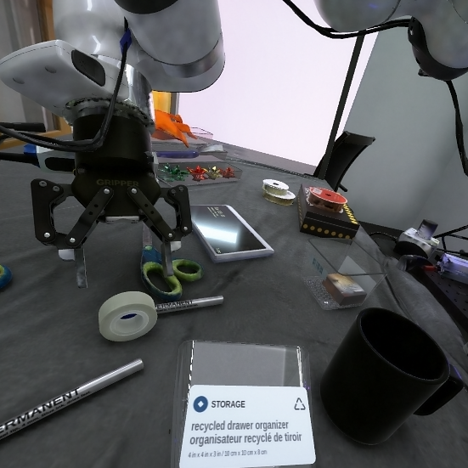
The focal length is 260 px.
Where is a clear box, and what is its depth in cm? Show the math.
Location: (256, 419)
Edges: (173, 414), (312, 414)
Span in the image = 312 - 173 = 139 px
Physical span ~ 8.8 cm
Distance = focal length * physical span / span in the image = 260 * 8.8 / 139 = 16.5 cm
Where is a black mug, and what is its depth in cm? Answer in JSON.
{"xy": [371, 359], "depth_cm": 21.2}
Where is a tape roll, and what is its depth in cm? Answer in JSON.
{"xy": [140, 324], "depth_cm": 28.0}
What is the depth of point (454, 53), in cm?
36.5
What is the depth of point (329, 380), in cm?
26.0
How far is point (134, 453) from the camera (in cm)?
20.3
